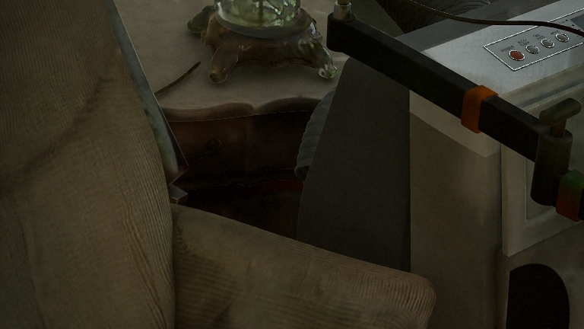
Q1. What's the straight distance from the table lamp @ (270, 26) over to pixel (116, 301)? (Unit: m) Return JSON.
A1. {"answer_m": 0.58}

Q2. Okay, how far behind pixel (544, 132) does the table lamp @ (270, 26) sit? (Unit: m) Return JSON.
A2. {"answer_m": 1.10}

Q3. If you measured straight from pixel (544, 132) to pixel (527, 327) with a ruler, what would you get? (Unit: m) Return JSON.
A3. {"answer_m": 0.73}

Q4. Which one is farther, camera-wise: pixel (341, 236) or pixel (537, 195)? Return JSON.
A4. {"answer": "pixel (341, 236)"}

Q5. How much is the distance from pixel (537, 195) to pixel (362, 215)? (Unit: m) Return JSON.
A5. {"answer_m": 0.77}

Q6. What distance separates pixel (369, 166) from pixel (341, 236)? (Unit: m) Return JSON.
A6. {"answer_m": 0.12}

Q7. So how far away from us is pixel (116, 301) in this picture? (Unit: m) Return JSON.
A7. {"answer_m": 1.97}

